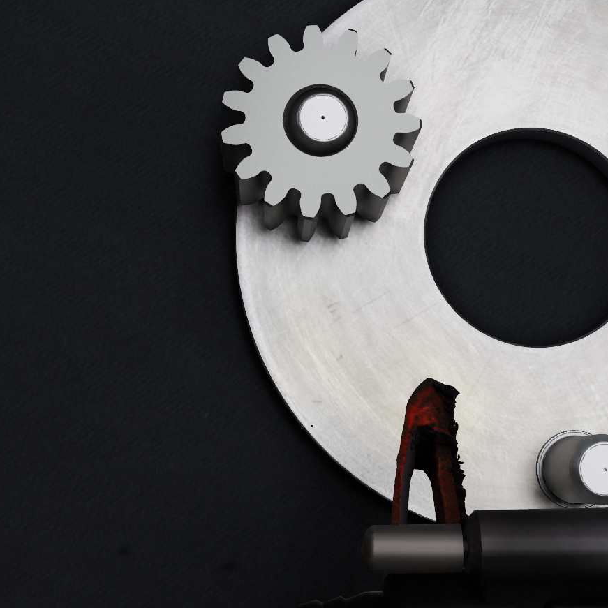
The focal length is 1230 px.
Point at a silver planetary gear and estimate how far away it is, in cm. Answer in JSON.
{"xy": [262, 151], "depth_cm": 25.4}
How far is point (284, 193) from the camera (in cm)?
25.3
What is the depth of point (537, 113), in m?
0.287
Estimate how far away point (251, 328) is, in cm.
27.4
